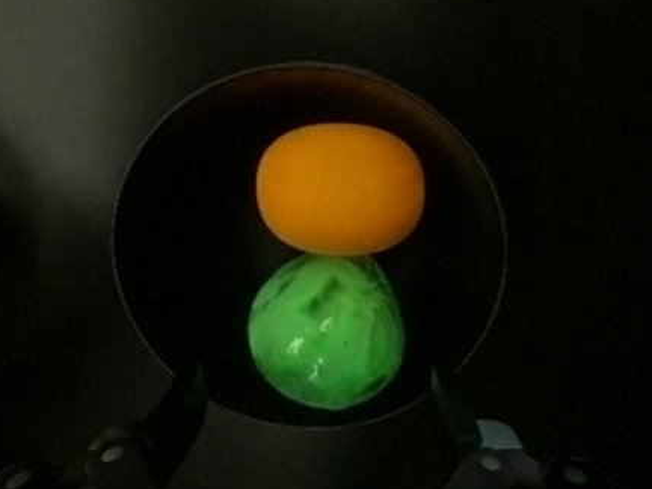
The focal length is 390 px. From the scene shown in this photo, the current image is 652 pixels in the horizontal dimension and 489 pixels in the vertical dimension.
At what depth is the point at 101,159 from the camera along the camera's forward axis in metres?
0.230

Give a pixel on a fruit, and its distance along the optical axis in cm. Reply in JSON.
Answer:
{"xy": [352, 165], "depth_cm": 14.5}

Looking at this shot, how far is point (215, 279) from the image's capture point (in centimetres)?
22.9

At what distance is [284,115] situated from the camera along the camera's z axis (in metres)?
0.194

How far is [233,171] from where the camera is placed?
214mm

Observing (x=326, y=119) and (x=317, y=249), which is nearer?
(x=317, y=249)

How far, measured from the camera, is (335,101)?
183 millimetres

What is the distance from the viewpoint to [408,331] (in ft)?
0.730

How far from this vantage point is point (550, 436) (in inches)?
10.75

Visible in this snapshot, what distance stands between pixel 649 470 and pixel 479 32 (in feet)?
1.095

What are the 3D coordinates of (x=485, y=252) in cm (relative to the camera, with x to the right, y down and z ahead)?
(7.6, 0.4, 18.0)

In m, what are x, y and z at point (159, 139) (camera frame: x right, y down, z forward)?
(-0.066, -0.042, 0.162)

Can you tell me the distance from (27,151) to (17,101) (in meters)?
0.026

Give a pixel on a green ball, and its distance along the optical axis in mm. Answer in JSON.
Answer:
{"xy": [335, 356], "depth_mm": 161}

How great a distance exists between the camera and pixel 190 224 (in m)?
0.214

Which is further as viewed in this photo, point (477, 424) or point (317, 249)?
point (317, 249)

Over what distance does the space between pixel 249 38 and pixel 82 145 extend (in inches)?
4.38

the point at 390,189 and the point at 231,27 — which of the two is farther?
the point at 231,27

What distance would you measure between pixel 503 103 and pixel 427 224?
0.248 ft
